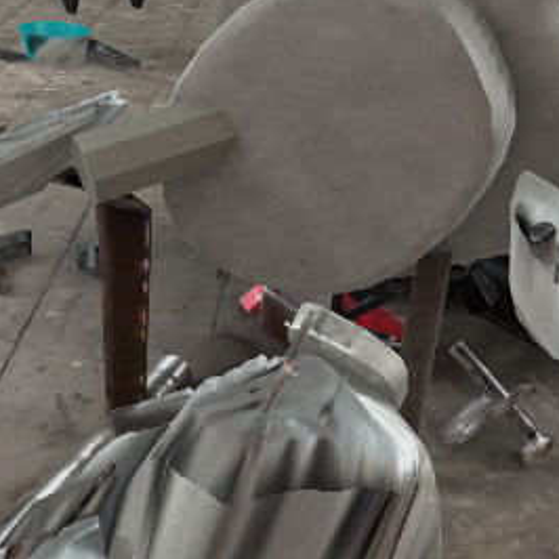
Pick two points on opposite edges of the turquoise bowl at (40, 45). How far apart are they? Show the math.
Actual size ≈ 11.3 cm
Edge pixels: (23, 42), (88, 42)
Size in pixels = 88 − 23 = 65 px
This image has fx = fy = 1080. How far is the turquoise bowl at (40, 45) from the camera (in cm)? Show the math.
Depth = focal length × actual size ÷ size in pixels = 1080 × 11.3 ÷ 65 = 187.8 cm
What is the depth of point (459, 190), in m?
0.594
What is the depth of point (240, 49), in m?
0.591
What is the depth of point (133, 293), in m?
0.845
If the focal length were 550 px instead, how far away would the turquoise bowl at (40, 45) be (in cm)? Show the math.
Depth = focal length × actual size ÷ size in pixels = 550 × 11.3 ÷ 65 = 95.6 cm
